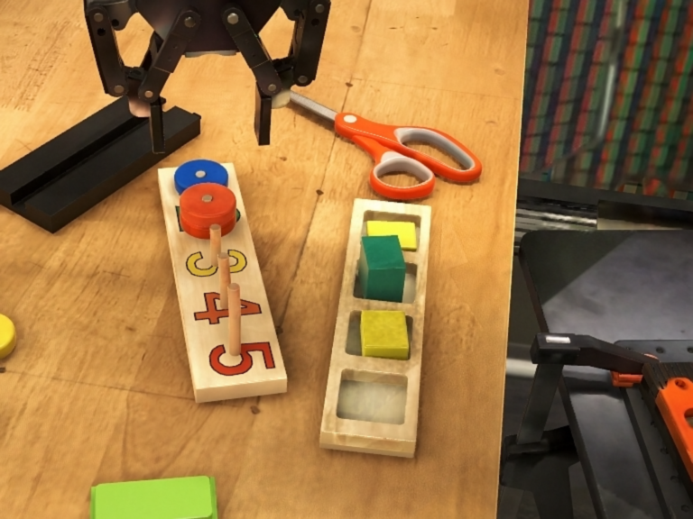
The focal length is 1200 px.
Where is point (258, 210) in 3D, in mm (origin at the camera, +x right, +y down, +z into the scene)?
(-61, -34, 830)

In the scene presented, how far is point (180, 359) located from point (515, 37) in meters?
0.473

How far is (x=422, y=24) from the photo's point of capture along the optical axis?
1041 millimetres

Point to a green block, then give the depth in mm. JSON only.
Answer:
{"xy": [387, 258], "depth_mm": 743}

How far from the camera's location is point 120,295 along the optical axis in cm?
75.6

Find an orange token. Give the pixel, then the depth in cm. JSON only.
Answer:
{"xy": [225, 210], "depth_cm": 77.4}

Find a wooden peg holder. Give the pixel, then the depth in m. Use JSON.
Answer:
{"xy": [205, 289], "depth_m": 0.746}

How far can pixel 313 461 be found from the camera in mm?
663

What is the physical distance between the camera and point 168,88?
940 millimetres

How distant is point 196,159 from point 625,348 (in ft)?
1.137

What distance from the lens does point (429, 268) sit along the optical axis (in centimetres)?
79.4

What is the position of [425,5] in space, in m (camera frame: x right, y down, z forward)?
(0.070, -0.226, 1.067)

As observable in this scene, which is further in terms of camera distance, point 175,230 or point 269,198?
point 269,198

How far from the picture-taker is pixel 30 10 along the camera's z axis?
1020 mm

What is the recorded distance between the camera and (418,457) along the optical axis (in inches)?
26.37

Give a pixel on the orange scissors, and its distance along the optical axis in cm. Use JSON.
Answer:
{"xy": [376, 141], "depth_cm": 88.7}

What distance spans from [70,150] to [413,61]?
30.4 cm

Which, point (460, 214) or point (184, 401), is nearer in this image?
point (184, 401)

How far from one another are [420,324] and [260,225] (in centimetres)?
14.9

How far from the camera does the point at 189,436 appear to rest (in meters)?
0.672

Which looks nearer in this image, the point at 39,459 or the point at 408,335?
the point at 39,459
